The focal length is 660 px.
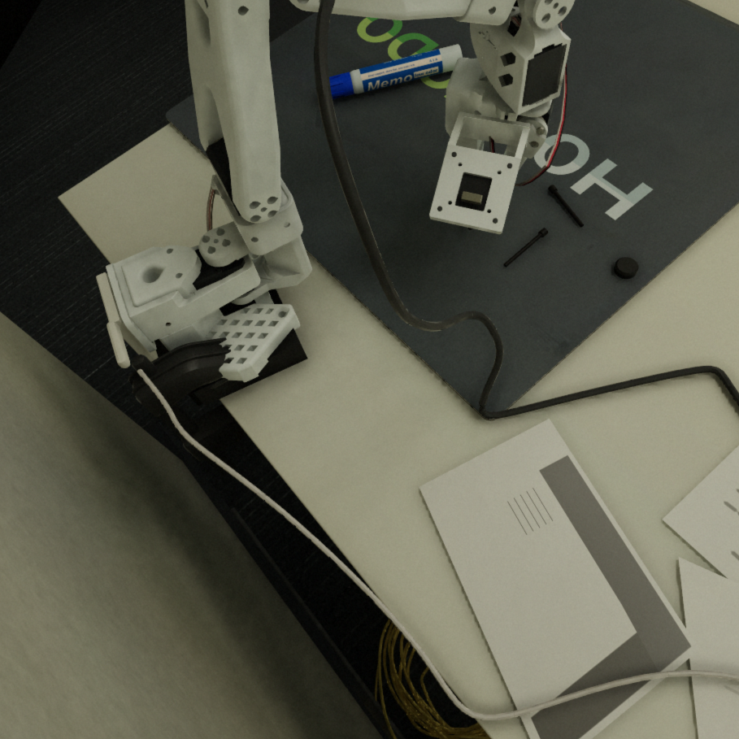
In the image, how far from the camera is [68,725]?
251 millimetres

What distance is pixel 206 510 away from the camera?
0.969 metres

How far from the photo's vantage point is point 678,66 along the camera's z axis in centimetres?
53.7

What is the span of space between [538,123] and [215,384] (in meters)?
0.264

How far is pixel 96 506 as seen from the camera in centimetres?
48.9

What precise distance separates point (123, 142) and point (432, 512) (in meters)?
1.557

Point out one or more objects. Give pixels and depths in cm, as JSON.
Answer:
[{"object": "printed card", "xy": [571, 558], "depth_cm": 38.1}, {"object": "blue marker", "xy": [396, 75], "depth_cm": 55.8}, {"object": "white printed paper sheet", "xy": [733, 509], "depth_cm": 38.1}, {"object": "white cable", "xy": [394, 622], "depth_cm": 34.7}]

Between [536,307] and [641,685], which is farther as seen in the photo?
[536,307]

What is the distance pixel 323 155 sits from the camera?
547 millimetres

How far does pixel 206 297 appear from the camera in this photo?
0.414 m

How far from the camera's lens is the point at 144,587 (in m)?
0.451

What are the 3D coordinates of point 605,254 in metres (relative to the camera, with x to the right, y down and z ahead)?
(0.166, -0.081, 0.467)

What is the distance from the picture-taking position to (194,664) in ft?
1.408

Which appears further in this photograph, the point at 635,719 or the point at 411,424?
the point at 411,424

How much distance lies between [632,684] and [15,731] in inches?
11.39

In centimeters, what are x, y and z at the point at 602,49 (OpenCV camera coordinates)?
(19.6, -26.9, 55.7)

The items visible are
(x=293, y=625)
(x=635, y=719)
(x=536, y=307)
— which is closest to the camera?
(x=635, y=719)

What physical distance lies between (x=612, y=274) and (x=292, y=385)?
23.5 cm
